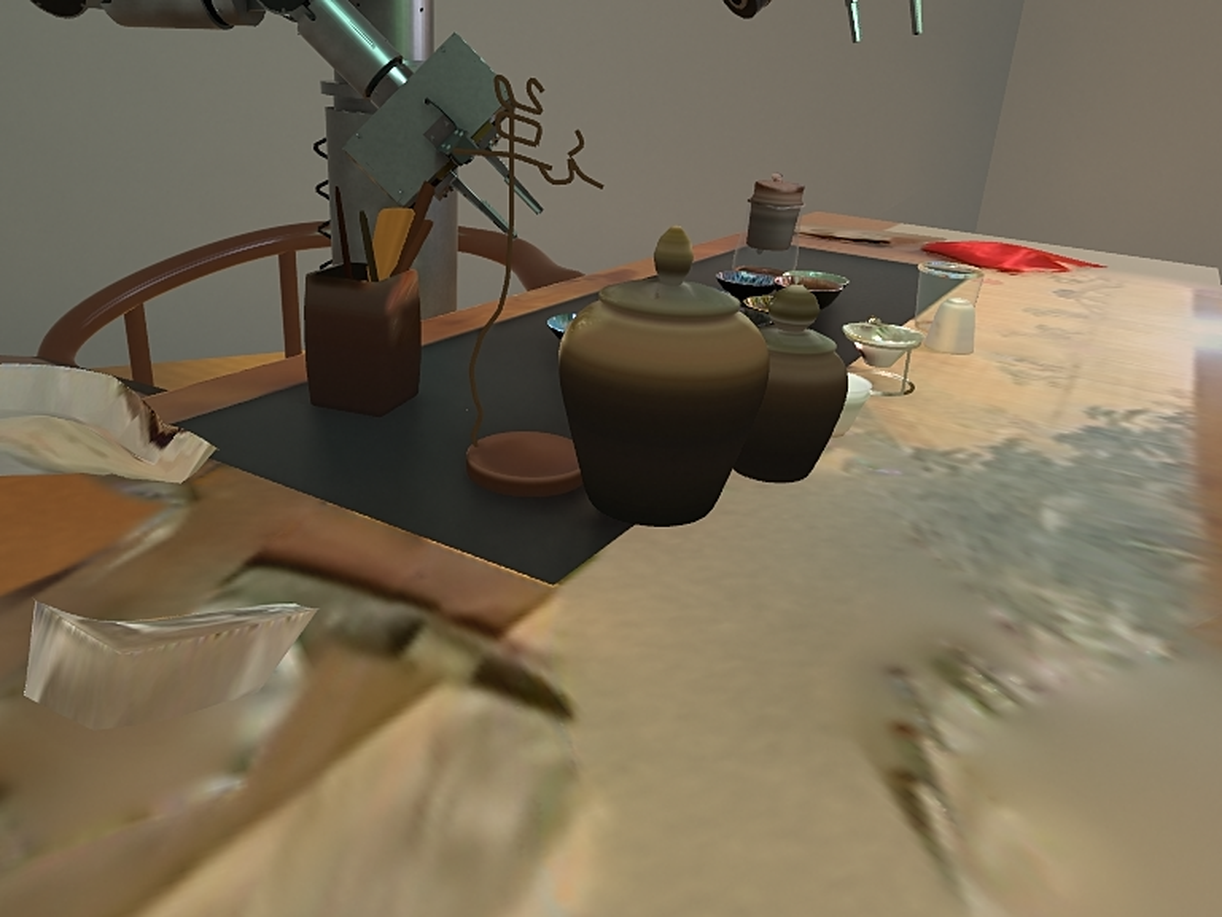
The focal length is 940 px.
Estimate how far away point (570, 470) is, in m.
0.625
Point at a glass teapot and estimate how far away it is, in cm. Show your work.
Position in the image: (778, 244)
Opposite edges: (744, 219), (800, 228)
Apparent span = sqrt((800 - 744)**2 + (228 - 219)**2) = 57 px
Actual span ~ 7.7 cm
Depth = focal length * actual span / apparent span = 940 * 7.7 / 57 = 127.0 cm
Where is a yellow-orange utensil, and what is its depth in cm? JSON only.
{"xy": [390, 234], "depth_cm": 67.7}
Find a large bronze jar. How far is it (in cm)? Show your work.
Position in the image: (678, 386)
Opposite edges: (564, 407), (752, 424)
Apparent span = sqrt((752 - 564)**2 + (424 - 407)**2) = 189 px
Actual span ~ 11.3 cm
Depth = focal length * actual span / apparent span = 940 * 11.3 / 189 = 56.2 cm
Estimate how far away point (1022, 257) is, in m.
1.540
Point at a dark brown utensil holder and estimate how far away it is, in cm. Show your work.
Position in the image: (368, 347)
Opposite edges: (362, 263), (362, 415)
Apparent span = 415 - 263 = 152 px
Actual span ~ 12.4 cm
Depth = focal length * actual span / apparent span = 940 * 12.4 / 152 = 76.7 cm
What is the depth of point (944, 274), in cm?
106.2
